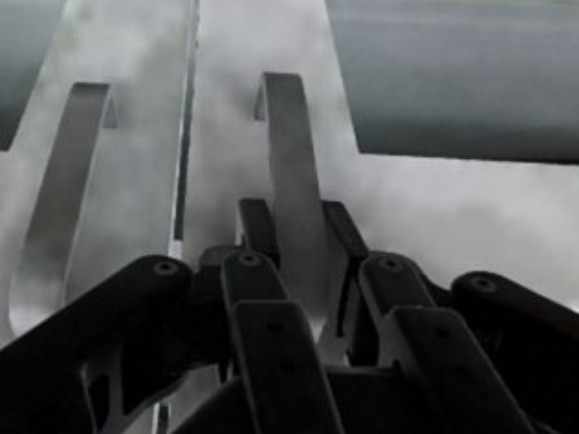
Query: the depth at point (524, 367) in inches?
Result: 5.2
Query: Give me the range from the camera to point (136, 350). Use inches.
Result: 5.0
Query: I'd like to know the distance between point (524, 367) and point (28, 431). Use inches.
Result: 4.0
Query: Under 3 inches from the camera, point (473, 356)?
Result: no
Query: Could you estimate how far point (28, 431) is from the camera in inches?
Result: 3.0
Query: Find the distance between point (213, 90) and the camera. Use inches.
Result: 9.0
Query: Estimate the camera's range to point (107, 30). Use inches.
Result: 10.1
